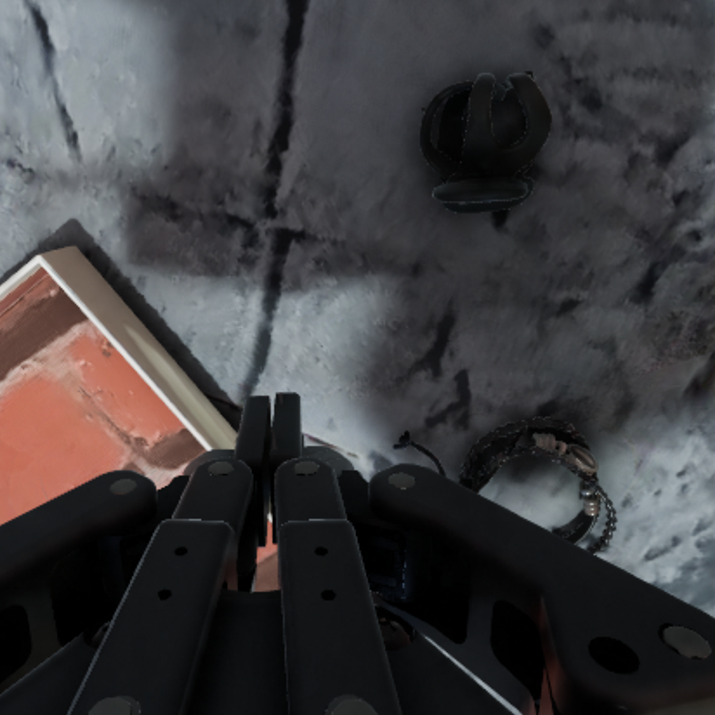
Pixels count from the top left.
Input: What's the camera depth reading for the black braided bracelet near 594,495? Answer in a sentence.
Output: It's 0.290 m away.
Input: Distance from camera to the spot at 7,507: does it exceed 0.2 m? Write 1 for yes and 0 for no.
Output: 1
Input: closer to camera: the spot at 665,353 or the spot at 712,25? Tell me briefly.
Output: Should be the spot at 712,25.
